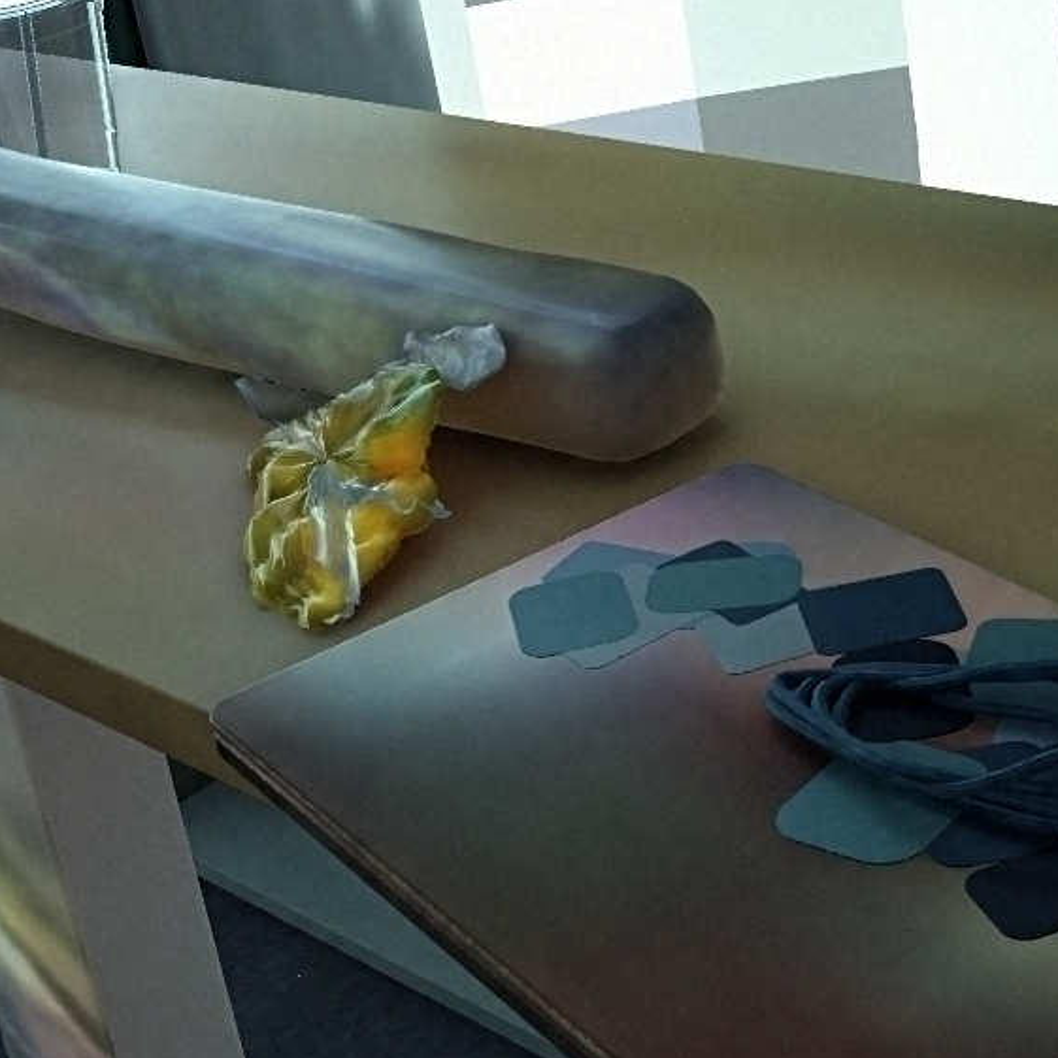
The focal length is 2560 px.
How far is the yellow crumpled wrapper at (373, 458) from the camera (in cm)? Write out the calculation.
Physical size ~ 9.7 cm
Endpoints: (252, 580), (442, 390)
Size in the image = sqrt((442 - 252)**2 + (580 - 390)**2) = 269 px
Depth = focal length * physical size / size in the image = 2560 * 9.7 / 269 = 92.3 cm
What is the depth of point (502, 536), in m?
0.910
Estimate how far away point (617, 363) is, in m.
0.911
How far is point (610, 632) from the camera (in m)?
0.801
